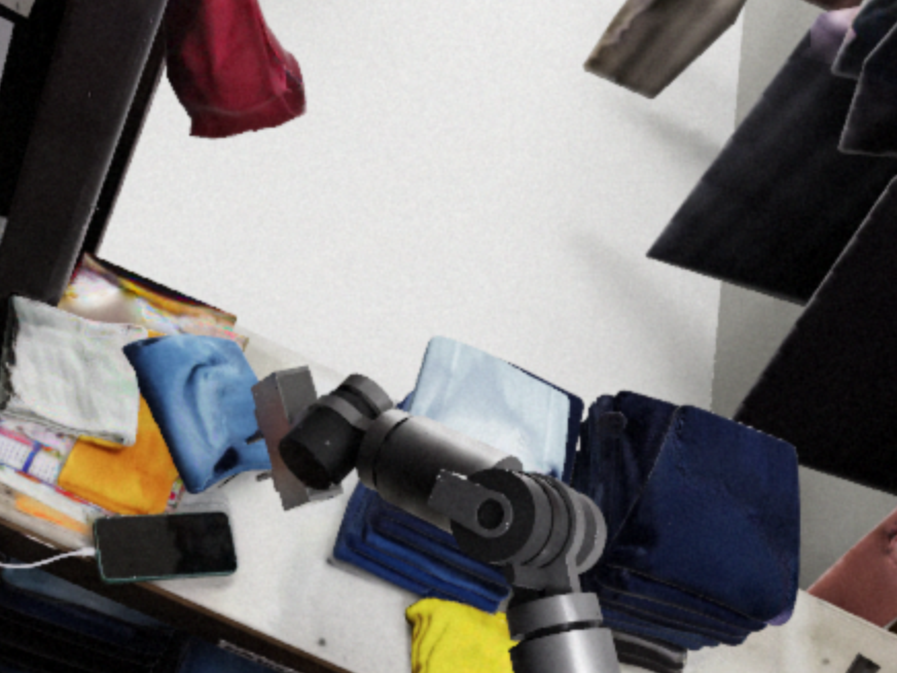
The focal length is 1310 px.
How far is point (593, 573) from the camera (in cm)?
149.3
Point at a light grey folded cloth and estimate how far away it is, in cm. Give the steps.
Pixel: (73, 359)
Edges: (2, 357), (137, 383)
Apparent size = sqrt((137 - 2)**2 + (383 - 357)**2) = 137 px
Physical size ~ 16.4 cm
Distance from the camera = focal length * physical size / apparent size = 1310 * 16.4 / 137 = 156.8 cm
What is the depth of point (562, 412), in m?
1.585
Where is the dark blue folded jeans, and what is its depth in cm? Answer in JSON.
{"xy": [731, 529], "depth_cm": 149.0}
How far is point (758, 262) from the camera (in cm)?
308.2
